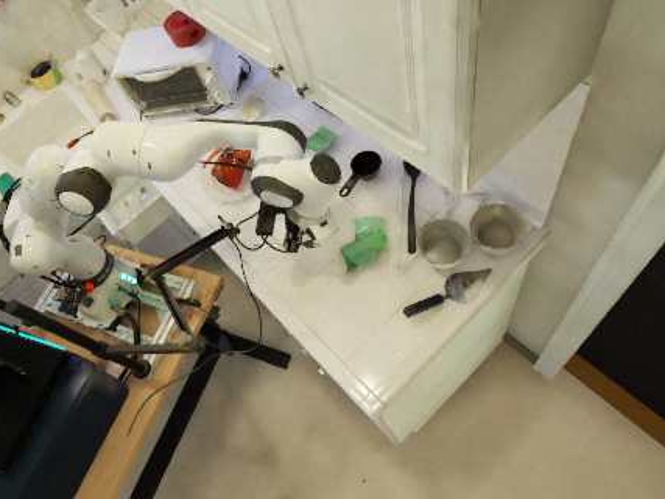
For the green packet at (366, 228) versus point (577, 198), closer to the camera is point (577, 198).
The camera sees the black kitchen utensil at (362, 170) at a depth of 1.38 m.
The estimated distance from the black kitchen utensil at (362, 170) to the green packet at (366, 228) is 0.20 m.
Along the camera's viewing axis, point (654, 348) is 1.84 m out.
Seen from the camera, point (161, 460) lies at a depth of 1.89 m.
